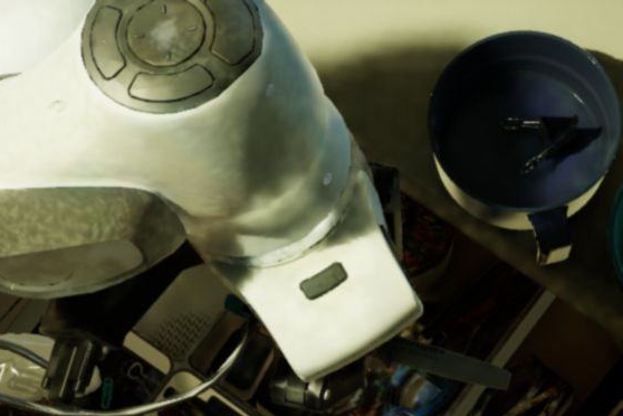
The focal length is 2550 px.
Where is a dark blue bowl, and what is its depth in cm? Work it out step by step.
Pixel: (504, 194)
Opposite edges: (479, 218), (563, 38)
Size in the image = √((563 − 479)² + (218 − 38)²) = 199 px
True size ≈ 11.2 cm
Distance = focal length × true size / size in the image = 2550 × 11.2 / 199 = 143.5 cm
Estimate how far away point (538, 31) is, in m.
1.435
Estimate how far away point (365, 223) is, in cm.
111.4
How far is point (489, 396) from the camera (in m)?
1.580
